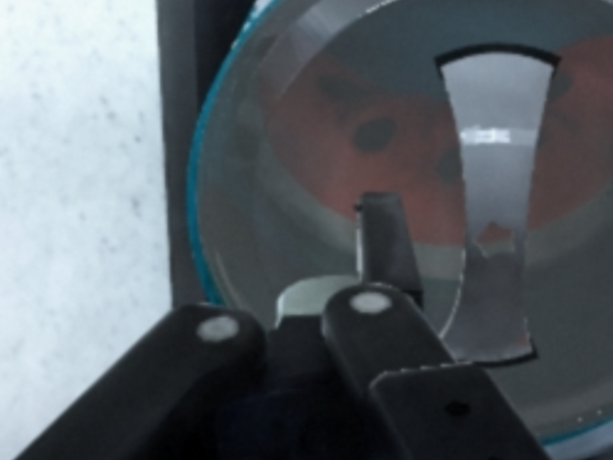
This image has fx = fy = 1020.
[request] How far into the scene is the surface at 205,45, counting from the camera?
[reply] approx. 0.270 m
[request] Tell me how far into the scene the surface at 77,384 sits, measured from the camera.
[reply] approx. 0.315 m
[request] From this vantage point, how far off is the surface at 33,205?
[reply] approx. 0.293 m
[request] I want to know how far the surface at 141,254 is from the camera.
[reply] approx. 0.299 m
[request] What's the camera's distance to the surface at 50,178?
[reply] approx. 0.290 m
